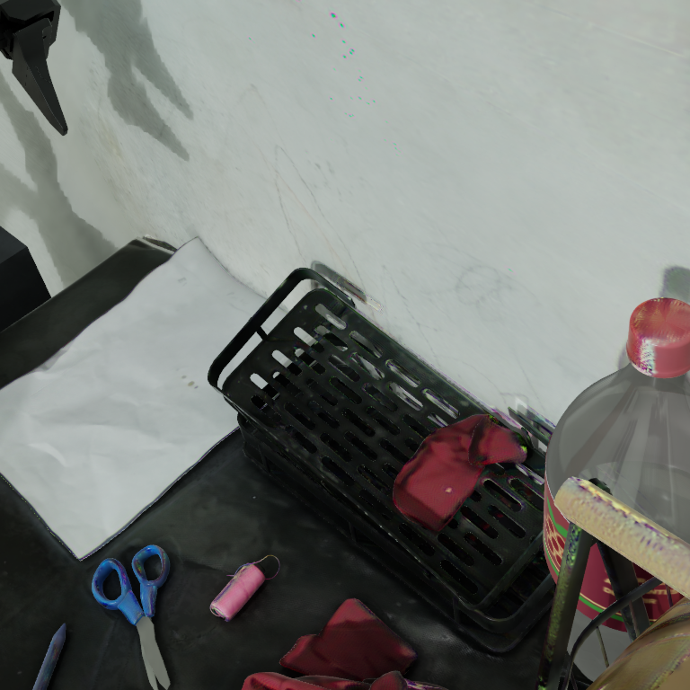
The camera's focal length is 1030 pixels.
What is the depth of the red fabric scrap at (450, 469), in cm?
79.8
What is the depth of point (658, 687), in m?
0.439
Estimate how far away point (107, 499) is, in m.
0.877
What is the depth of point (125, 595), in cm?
80.6
